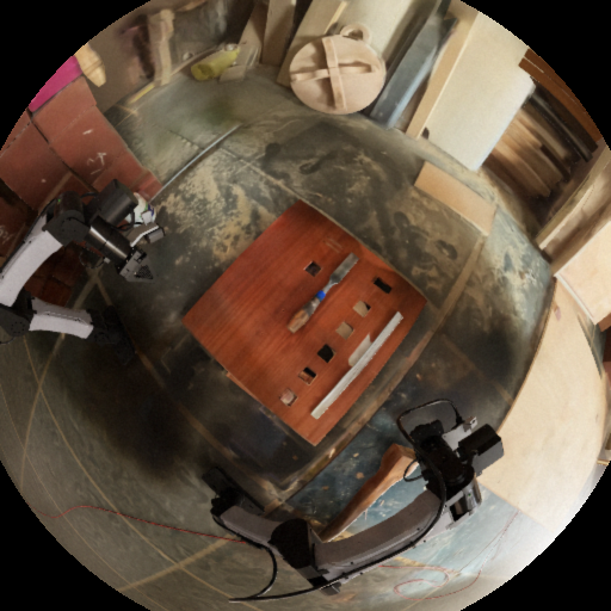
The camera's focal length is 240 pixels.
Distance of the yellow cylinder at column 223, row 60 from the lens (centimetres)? The camera is 80.3 cm from the yellow cylinder at column 223, row 60.
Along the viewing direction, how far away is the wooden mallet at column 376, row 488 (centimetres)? Depth: 45.7 cm.
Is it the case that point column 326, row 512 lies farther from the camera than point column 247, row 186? No
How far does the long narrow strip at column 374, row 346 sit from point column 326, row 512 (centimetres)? Close to 51.2 cm.
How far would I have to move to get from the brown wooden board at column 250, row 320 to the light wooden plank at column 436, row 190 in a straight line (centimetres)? About 75.4 cm, straight-line.
